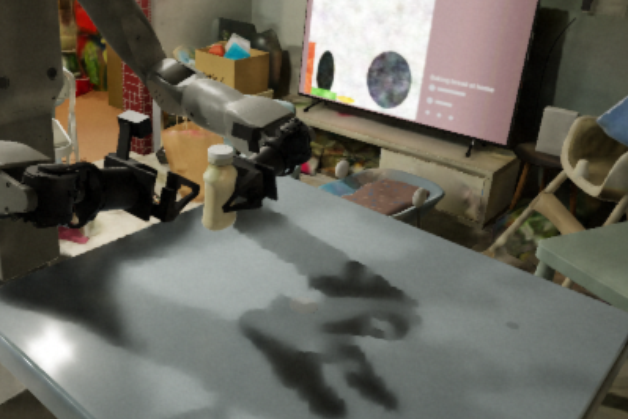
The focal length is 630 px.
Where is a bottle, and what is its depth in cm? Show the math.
Location: (219, 191)
Opposite edges: (218, 231), (220, 165)
Size in pixels = sqrt((220 - 218)^2 + (231 - 165)^2) = 66 px
Physical size ≈ 11.2 cm
Distance from the camera = focal length * physical size / size in pixels = 630 * 11.2 / 66 = 106.9 cm
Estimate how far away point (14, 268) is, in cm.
153.3
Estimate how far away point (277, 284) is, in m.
1.09
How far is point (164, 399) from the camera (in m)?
0.83
